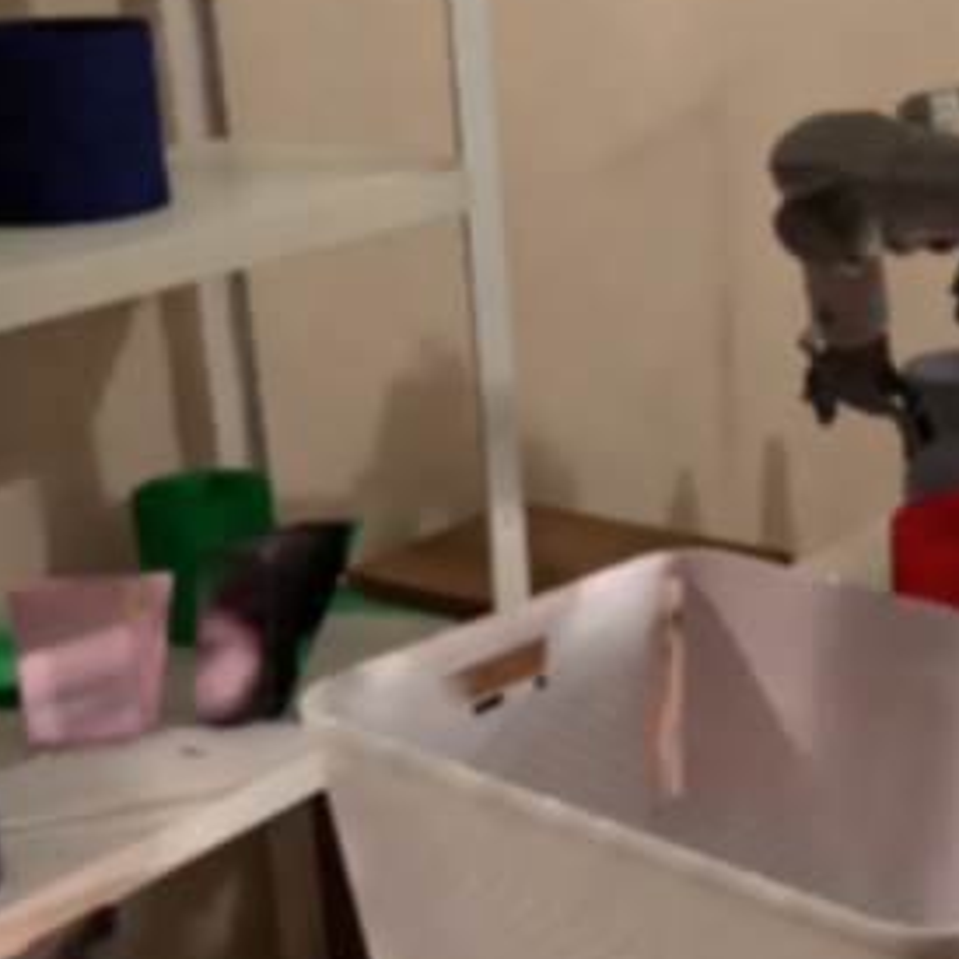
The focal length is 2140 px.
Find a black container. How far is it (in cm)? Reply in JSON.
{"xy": [281, 614], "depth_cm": 165.8}
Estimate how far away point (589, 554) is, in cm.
209.8
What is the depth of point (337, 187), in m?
1.57
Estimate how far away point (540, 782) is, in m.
1.40
